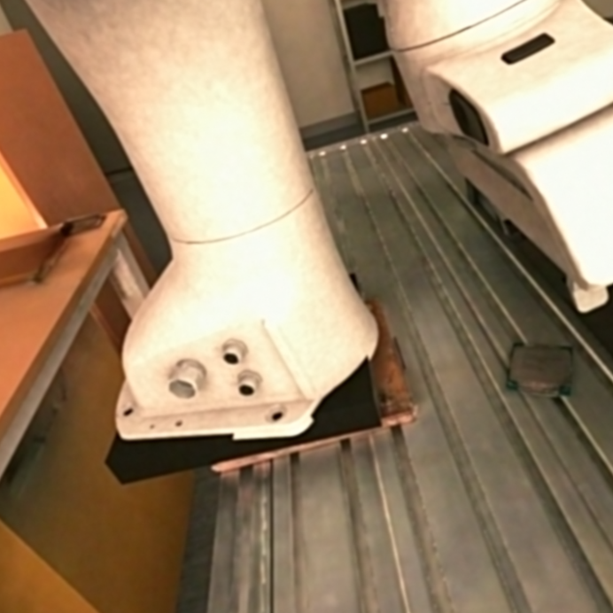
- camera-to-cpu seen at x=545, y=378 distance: 14.6 inches
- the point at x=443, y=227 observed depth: 24.1 inches
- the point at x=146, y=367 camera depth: 15.2 inches
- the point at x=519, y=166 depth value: 8.0 inches
